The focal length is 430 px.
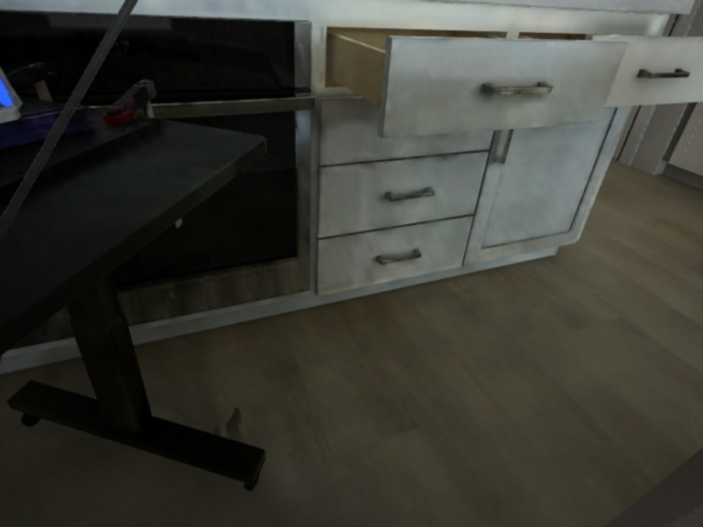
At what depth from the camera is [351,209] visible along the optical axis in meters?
1.189

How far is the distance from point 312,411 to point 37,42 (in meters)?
0.951

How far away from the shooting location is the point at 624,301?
1588 millimetres

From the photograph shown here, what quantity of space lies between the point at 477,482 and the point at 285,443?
45.1 cm

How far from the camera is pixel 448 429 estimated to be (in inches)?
42.69

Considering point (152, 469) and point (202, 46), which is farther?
point (152, 469)

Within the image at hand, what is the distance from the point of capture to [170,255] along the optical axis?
41.01 inches

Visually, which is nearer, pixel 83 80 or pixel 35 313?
pixel 83 80

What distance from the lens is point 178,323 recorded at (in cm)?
128.0

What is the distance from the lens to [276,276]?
3.937 ft

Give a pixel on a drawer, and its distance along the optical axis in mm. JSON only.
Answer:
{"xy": [342, 252], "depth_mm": 1257}

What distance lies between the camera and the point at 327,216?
117.0cm

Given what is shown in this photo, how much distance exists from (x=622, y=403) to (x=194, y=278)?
1.207 m

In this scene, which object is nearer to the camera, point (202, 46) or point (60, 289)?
point (60, 289)

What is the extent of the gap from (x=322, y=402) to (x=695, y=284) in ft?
5.199

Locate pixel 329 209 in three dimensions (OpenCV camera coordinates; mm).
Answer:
(-58, -145, 1162)

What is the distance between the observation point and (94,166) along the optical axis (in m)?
0.485

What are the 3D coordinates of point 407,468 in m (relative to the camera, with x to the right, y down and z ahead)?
(0.130, 0.473, 0.990)
